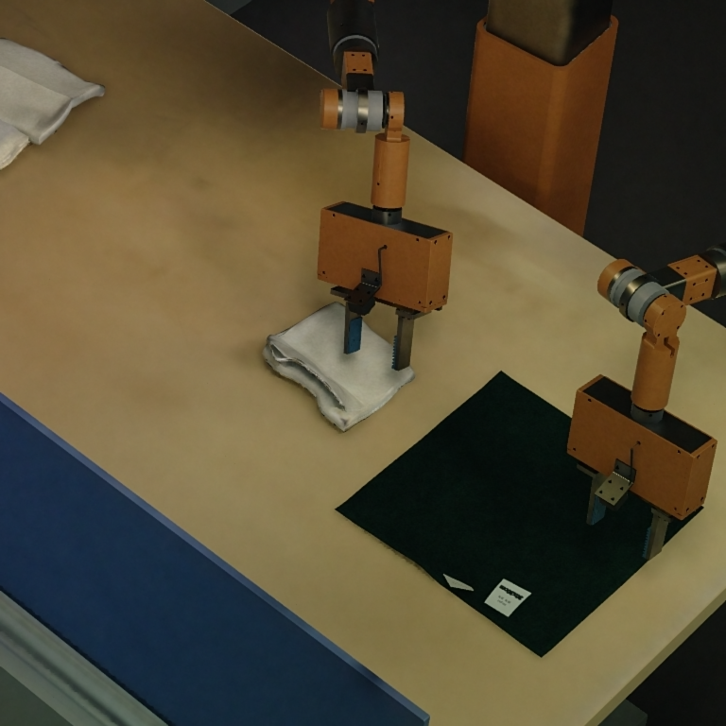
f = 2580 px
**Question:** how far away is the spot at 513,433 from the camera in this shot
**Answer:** 10.0 feet

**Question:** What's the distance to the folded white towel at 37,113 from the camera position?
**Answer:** 11.0 feet

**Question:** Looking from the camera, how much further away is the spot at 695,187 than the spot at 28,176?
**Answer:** 3.8 feet

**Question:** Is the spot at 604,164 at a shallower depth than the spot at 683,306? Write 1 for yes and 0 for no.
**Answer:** 0

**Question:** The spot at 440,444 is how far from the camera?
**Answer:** 9.9 feet

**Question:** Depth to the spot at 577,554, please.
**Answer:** 9.6 feet

